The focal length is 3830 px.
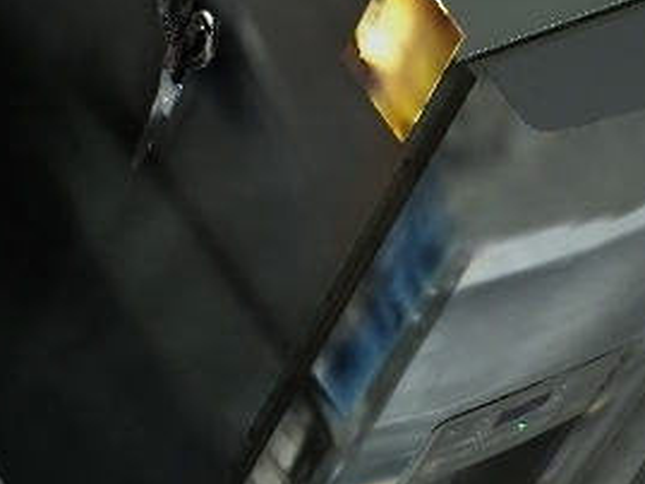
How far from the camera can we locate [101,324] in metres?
3.289

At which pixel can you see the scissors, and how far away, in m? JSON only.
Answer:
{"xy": [154, 118], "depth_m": 3.093}

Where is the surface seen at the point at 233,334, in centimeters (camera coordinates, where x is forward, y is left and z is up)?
(312.4, 7.2, -7.5)

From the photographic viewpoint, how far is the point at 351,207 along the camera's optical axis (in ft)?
9.631

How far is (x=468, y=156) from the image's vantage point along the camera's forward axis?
2800 mm

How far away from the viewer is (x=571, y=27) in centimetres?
283.8

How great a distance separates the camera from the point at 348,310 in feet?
9.789

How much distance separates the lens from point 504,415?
3172mm

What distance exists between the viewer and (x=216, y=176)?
10.082 feet

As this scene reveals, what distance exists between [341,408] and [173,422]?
0.253 meters

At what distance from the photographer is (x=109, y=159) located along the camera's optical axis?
10.490ft

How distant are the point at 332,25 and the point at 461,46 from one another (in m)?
0.138

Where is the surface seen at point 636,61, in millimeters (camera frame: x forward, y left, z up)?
(2804, -228, 131)
